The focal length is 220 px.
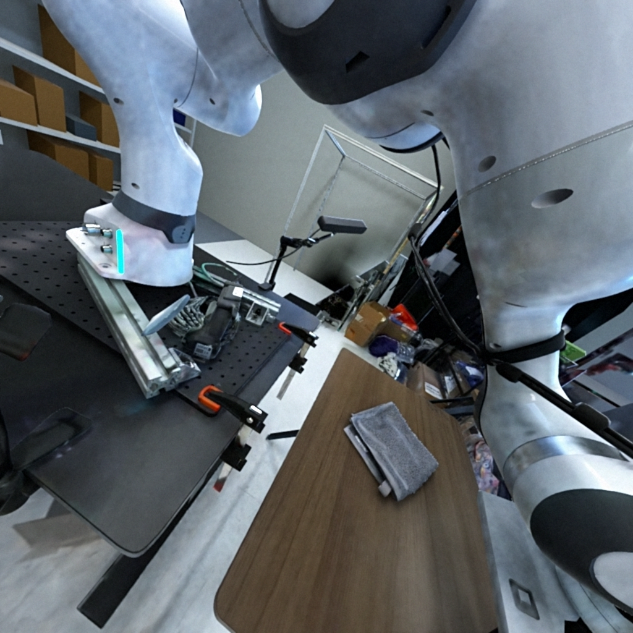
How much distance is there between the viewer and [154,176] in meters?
0.337

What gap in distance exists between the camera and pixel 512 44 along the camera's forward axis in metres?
0.107

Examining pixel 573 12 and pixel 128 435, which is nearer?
pixel 573 12

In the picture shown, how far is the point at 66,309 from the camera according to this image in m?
0.358

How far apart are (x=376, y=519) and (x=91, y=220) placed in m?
0.729

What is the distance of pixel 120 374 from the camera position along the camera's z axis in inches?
13.01

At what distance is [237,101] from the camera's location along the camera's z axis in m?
0.305

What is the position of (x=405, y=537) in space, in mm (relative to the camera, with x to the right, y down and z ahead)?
(153, 378, 381)

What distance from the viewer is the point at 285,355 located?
51.9cm

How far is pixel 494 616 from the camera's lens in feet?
1.137

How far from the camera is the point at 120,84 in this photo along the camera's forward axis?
26.9 centimetres

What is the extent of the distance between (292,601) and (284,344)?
0.399 meters

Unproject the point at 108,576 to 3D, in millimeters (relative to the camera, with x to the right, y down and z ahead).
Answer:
(-545, 681, 584)

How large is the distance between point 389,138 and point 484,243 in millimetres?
127

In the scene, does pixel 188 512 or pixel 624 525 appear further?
pixel 188 512

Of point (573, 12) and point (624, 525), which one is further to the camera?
point (624, 525)

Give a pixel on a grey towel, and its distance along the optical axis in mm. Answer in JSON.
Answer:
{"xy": [405, 472], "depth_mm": 459}

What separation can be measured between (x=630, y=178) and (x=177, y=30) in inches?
17.42
